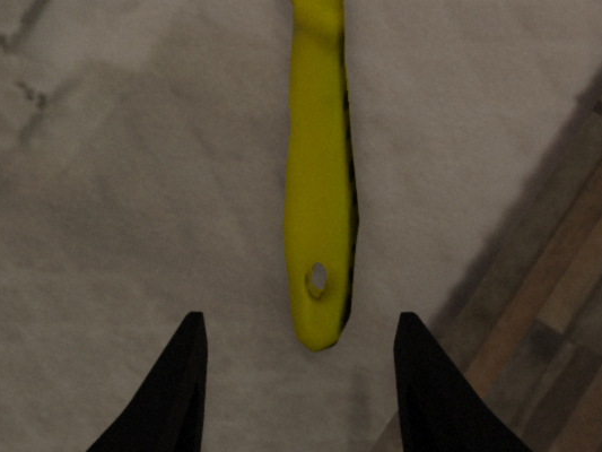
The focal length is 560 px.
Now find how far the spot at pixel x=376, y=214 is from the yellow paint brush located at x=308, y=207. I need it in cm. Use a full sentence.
Measured point to point, the yellow paint brush located at x=308, y=207 and the spot at pixel x=376, y=214 are 2.2cm apart.

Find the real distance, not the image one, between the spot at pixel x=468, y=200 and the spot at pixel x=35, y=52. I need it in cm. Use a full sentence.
The actual distance between the spot at pixel x=468, y=200 and the spot at pixel x=35, y=52 is close to 13.3cm.

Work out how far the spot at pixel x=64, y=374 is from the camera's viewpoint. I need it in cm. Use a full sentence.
Measured from the camera, the spot at pixel x=64, y=374 is 17.1cm away.

